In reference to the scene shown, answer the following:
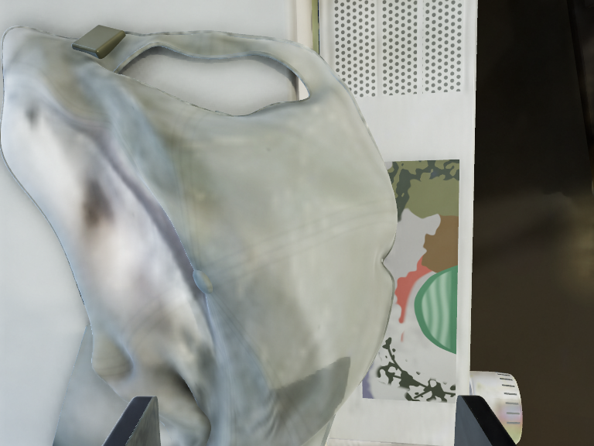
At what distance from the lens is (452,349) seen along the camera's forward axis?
0.37 m

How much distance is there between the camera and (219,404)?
0.623 feet

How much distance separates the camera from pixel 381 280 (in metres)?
0.19

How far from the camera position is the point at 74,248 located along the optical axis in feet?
0.70

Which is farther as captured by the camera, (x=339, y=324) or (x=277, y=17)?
(x=277, y=17)

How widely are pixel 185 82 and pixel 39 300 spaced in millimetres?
135

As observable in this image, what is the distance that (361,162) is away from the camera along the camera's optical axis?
0.18 metres

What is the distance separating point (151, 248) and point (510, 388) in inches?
12.98

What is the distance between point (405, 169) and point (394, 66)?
7.9cm

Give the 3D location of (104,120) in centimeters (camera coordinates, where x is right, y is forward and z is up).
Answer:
(-7.8, 18.5, 4.1)

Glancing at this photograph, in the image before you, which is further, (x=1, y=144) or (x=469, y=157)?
(x=469, y=157)

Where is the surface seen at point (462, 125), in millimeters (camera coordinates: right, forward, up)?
(126, 346, 74)

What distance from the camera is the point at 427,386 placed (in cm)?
37.8

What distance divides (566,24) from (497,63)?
135mm

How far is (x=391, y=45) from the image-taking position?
0.35m

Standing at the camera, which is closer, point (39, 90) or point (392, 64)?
point (39, 90)

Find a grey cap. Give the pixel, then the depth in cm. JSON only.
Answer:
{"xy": [242, 239], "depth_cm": 14.9}

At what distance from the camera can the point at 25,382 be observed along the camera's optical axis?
24.3 centimetres
